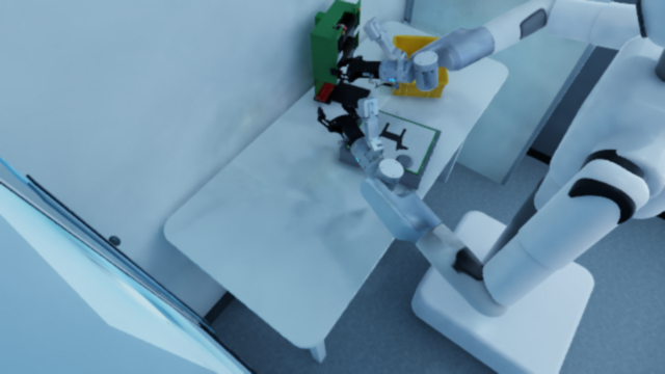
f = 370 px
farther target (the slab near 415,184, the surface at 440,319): surface at 440,319
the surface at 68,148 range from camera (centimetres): 68
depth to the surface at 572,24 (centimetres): 85
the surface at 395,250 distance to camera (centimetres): 173
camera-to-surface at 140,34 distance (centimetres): 69
